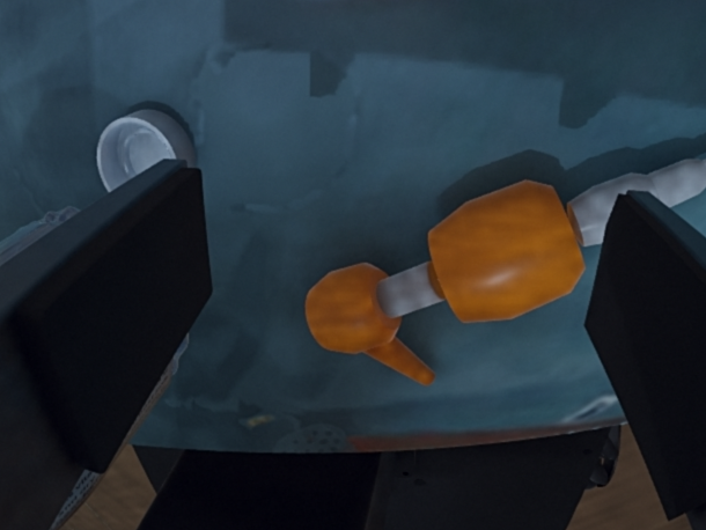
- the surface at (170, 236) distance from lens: 6.5 centimeters
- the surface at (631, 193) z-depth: 6.8 centimeters
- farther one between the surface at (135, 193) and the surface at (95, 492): the surface at (95, 492)
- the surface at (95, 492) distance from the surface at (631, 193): 166.1 centimeters
